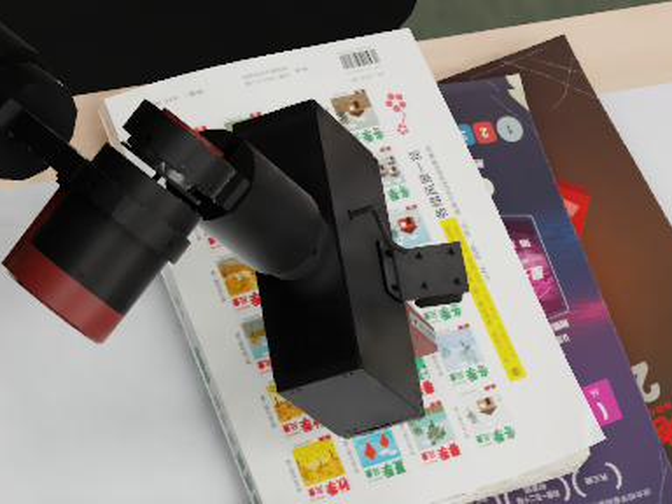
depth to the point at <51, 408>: 170 cm
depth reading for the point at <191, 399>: 174 cm
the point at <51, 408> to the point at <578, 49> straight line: 45 cm
